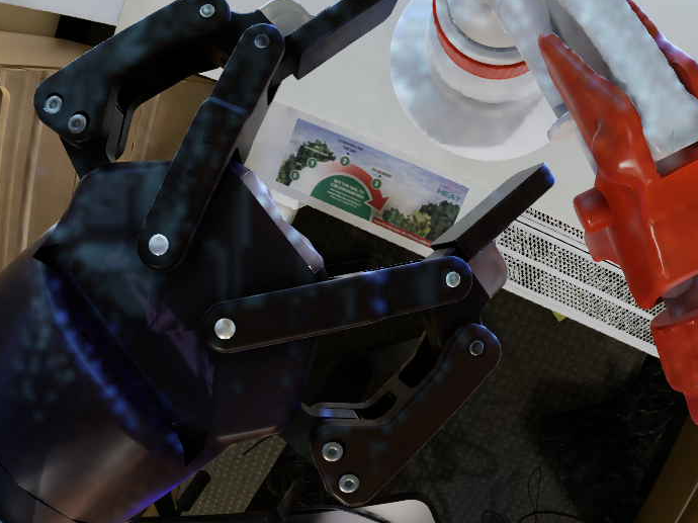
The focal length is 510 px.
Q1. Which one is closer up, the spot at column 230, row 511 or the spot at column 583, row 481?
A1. the spot at column 583, row 481

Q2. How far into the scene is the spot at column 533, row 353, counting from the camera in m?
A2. 1.18 meters

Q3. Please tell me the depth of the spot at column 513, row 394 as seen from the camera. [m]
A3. 1.22 meters

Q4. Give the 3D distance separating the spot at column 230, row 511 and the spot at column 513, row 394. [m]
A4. 1.01 meters

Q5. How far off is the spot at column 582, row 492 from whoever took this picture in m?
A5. 1.21 meters

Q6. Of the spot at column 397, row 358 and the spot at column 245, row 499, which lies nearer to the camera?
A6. the spot at column 397, row 358

